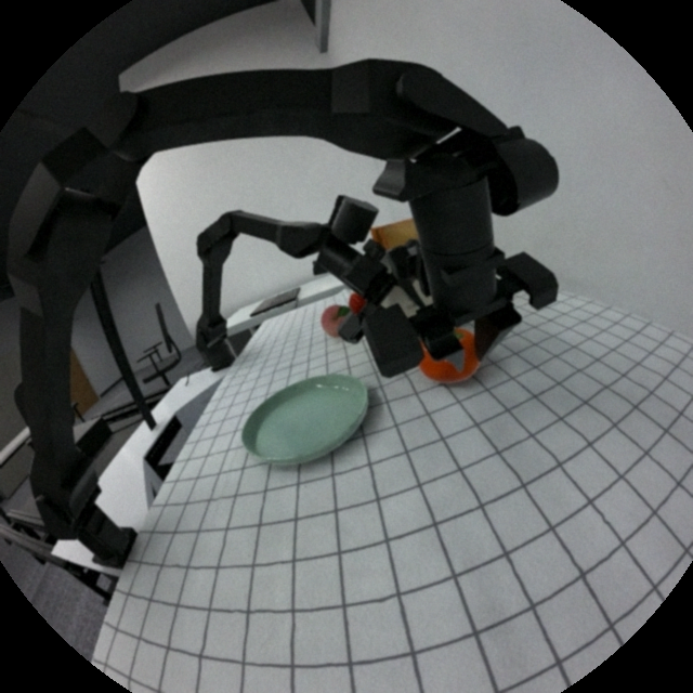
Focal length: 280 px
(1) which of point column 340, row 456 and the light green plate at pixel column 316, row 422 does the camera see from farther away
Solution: Checking point column 340, row 456 against the light green plate at pixel column 316, row 422, the farther from the camera turns out to be the light green plate at pixel column 316, row 422.
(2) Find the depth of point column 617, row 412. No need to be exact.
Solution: The camera sees point column 617, row 412 at a depth of 18 cm.
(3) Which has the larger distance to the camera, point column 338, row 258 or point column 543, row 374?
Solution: Of point column 338, row 258 and point column 543, row 374, the more remote from the camera is point column 338, row 258.
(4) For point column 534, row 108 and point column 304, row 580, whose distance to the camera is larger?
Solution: Comparing point column 534, row 108 with point column 304, row 580, the object at greater depth is point column 534, row 108.
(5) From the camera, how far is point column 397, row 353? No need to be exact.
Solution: From the lens, point column 397, row 353 is about 21 cm away.
